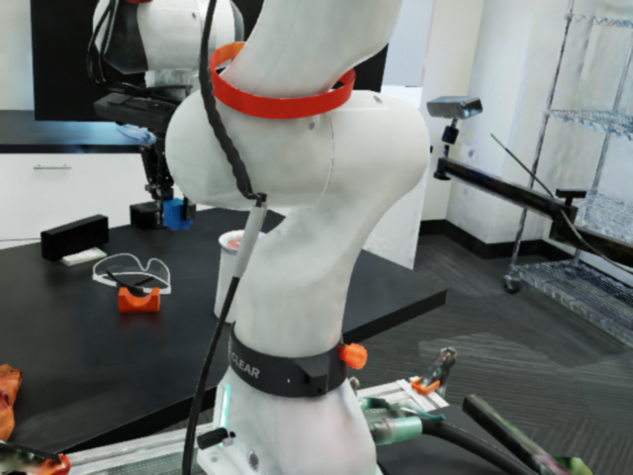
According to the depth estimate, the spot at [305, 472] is 600 millimetres from the camera.
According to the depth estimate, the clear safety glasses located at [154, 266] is 1141 millimetres from the camera.
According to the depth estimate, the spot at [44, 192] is 2406 millimetres from the camera.
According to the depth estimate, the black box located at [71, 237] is 1181 millimetres from the camera.
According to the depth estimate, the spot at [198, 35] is 793 millimetres from the camera.
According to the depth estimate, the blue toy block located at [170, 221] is 997 millimetres from the camera.
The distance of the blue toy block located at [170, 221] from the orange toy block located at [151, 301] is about 132 millimetres.
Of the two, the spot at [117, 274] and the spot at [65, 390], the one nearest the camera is the spot at [65, 390].
